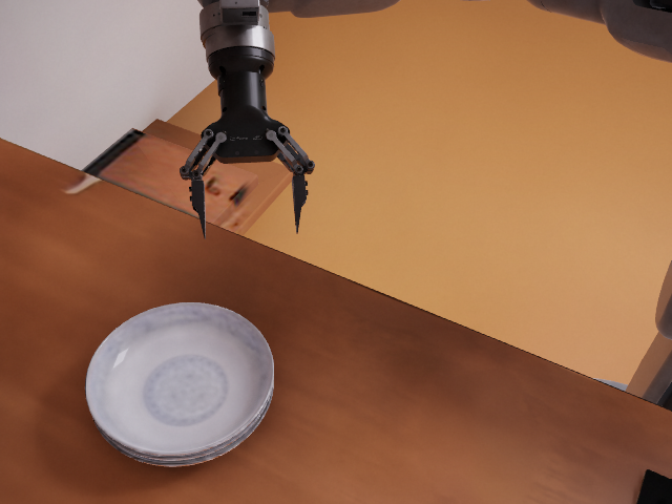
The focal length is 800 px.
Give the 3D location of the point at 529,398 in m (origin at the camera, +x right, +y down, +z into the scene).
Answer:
(0.228, 0.172, 0.939)

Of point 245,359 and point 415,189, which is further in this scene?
point 415,189

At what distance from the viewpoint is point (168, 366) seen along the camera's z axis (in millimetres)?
915

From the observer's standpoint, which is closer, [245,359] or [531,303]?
[245,359]

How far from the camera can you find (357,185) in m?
2.54

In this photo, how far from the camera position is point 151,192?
2.36m

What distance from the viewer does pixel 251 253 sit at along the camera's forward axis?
43.06 inches

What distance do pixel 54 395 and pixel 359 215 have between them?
5.220 feet

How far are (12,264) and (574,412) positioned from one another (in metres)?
0.74

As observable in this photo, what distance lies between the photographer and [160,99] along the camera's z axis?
2664 millimetres

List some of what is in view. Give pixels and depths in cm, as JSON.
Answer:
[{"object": "white plate", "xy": [163, 399], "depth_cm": 88.3}]

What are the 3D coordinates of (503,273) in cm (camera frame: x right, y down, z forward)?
(48.0, 6.2, 228.2)

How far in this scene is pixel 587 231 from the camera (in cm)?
241.4

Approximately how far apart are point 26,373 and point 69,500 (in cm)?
18.3

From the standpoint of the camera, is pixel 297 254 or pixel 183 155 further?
pixel 183 155

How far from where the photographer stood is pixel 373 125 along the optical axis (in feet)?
9.06

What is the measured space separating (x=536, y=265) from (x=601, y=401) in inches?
55.24

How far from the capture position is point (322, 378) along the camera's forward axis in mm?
949
